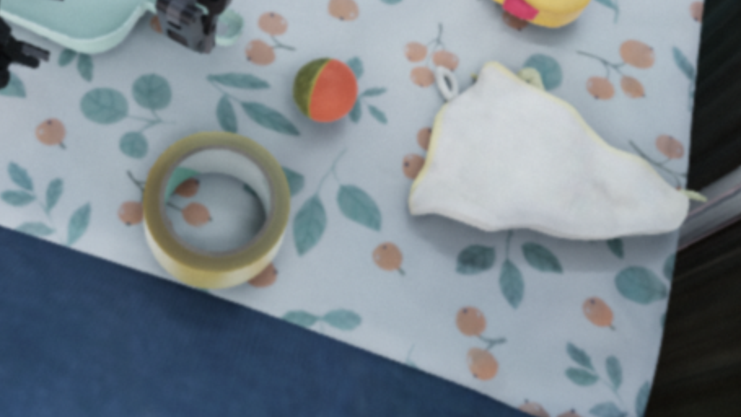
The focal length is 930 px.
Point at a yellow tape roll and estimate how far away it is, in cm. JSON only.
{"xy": [170, 165], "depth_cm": 63.9}
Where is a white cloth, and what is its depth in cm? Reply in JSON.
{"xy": [590, 184], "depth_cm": 70.3}
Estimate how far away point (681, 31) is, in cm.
80.0
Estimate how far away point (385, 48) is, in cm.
75.3
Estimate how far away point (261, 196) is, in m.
0.682
